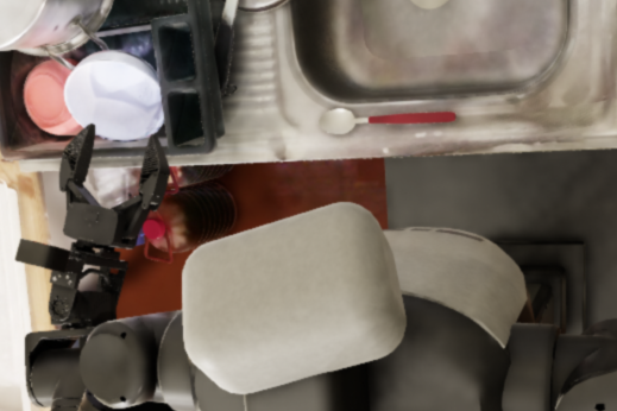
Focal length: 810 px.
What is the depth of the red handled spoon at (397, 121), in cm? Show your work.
Actual span ≈ 19.7 cm
Edges: (318, 121), (450, 121)
Apparent span = 450 − 318 = 132 px
Depth = focal length × actual span ÷ apparent span = 810 × 19.7 ÷ 132 = 120.9 cm
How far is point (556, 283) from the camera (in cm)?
155.3
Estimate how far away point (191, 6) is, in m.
1.134
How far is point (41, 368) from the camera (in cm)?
104.6
